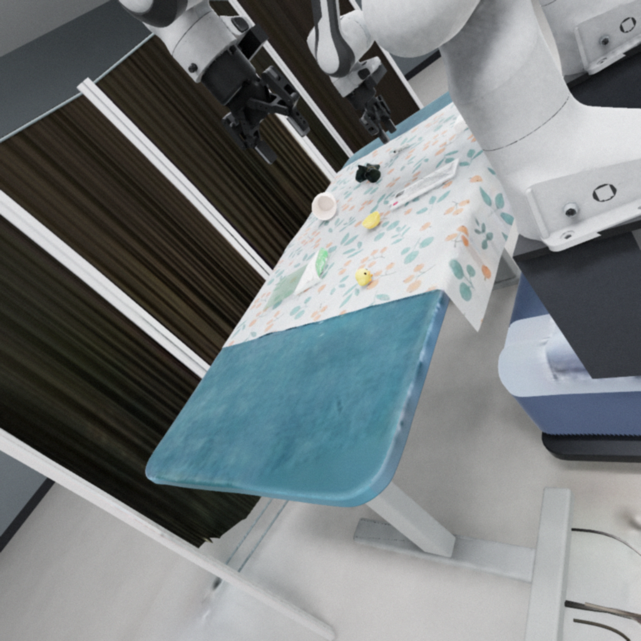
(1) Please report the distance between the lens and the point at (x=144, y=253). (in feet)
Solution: 4.7 feet
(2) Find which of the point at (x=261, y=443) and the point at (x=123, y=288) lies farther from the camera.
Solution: The point at (x=123, y=288)
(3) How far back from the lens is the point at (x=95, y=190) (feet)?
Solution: 4.5 feet
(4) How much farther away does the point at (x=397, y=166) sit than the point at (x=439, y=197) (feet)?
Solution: 1.1 feet
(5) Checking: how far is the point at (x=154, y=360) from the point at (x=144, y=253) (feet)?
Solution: 1.1 feet
